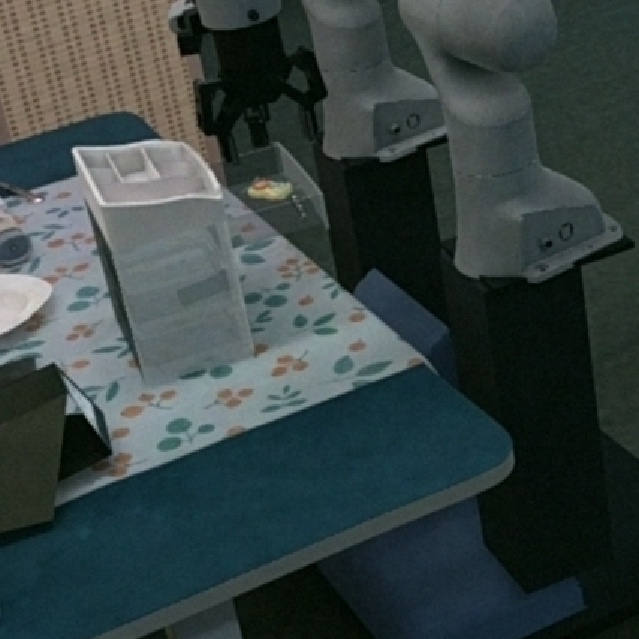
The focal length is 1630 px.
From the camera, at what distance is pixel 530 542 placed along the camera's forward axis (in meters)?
2.264

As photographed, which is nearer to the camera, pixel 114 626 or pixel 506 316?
pixel 114 626

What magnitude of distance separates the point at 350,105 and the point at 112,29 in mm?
1006

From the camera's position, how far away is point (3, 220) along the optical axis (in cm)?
242.3

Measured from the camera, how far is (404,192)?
8.377ft

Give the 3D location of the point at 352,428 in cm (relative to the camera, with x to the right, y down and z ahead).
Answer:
(3.7, 12.3, 184.3)

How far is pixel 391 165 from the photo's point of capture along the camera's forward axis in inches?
99.45

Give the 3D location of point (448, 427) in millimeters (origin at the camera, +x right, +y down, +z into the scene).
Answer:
(143, 119, 1810)

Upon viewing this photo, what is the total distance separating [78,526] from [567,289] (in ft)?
2.376

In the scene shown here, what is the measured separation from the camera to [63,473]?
6.018 feet

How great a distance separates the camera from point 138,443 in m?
1.895

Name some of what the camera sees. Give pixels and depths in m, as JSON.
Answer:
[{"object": "white plate", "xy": [9, 297], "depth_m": 2.280}, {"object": "black open cardboard box", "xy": [17, 440], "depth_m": 1.801}]

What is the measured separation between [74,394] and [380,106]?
0.823 metres

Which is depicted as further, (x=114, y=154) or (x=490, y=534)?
(x=490, y=534)

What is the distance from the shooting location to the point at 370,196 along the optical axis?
2.535 m

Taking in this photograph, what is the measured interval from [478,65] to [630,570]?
3.112 ft

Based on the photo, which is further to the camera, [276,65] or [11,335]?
[11,335]

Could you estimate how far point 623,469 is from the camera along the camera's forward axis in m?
2.767
